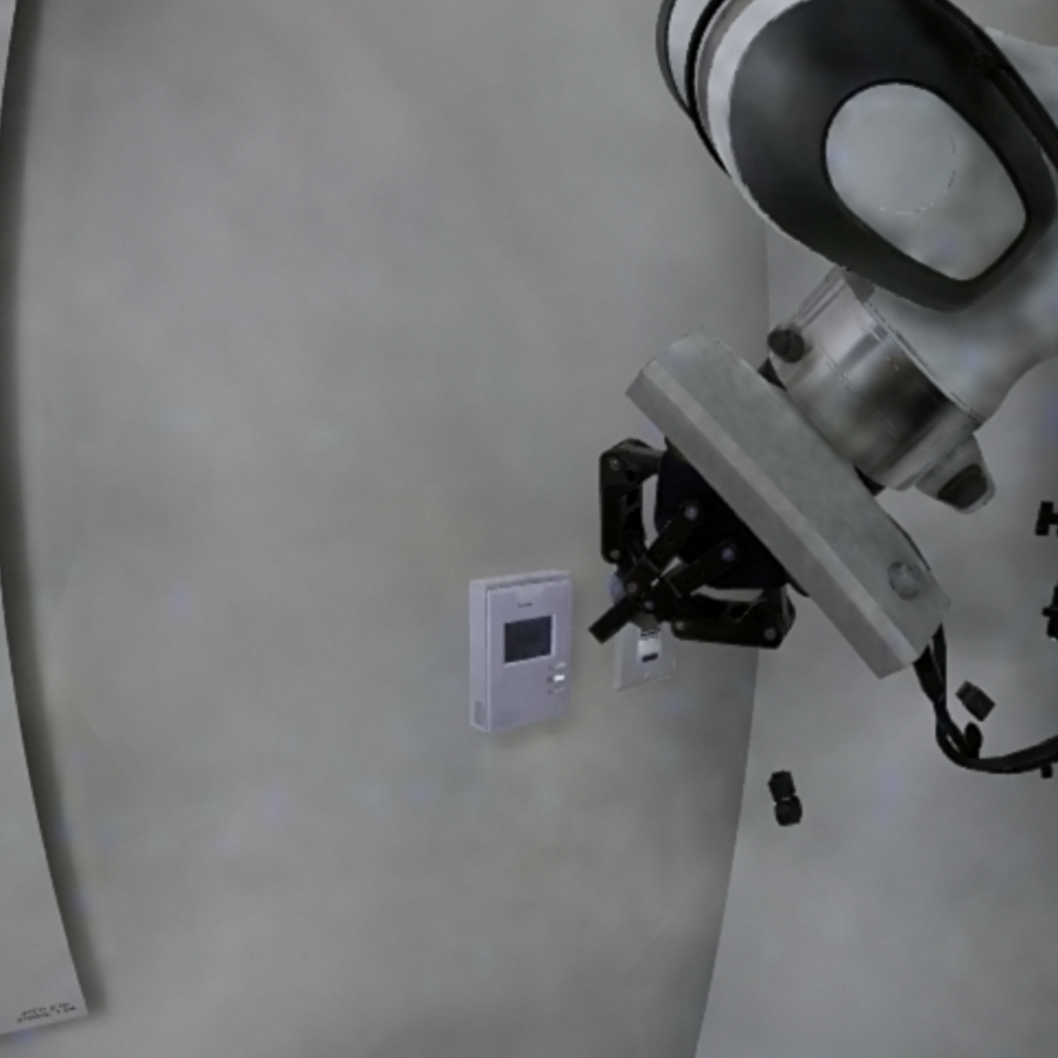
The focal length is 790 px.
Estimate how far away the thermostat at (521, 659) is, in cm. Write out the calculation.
Actual size ≈ 11.6 cm
Opposite edges: (521, 575), (521, 725)
Size in the image = 725 - 575 = 150 px
Depth = focal length × actual size / size in the image = 790 × 11.6 / 150 = 61.1 cm
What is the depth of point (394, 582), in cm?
55.2
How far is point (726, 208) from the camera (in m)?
0.659
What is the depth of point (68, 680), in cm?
44.5
